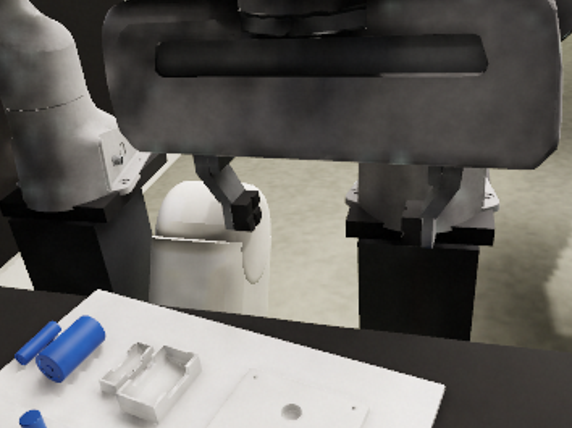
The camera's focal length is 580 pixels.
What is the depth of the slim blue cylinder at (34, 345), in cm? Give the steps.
Real size ~ 5.1 cm
Opposite edges: (17, 362), (57, 324)
Size in the image = sqrt((57 - 17)**2 + (362 - 324)**2) = 55 px
Distance from the camera = focal length * real size / size in the image = 580 * 5.1 / 55 = 53.8 cm
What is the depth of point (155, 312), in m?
0.60
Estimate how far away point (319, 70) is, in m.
0.24
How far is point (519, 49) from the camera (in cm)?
21.1
